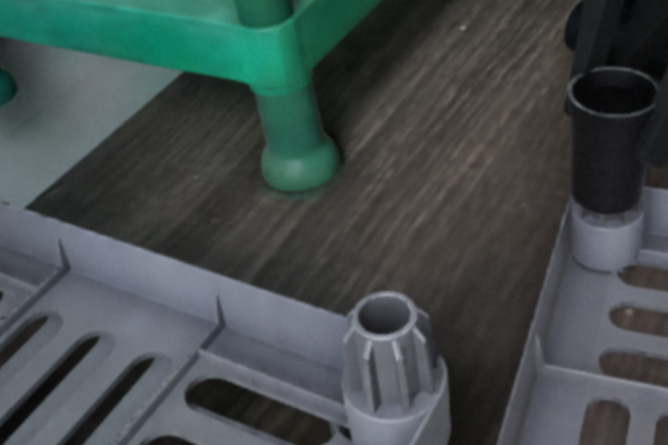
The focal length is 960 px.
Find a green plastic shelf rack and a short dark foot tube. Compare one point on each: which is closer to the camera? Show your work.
Green plastic shelf rack: at (90, 11), depth ≈ 37.0 cm
Short dark foot tube: at (599, 177), depth ≈ 29.3 cm
Compare the depths: 29.3 < 37.0
Closer: short dark foot tube
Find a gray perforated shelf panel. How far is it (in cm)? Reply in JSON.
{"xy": [554, 354], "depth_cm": 28.9}
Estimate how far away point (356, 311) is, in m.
0.206
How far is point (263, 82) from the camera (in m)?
0.343
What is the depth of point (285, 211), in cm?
36.1
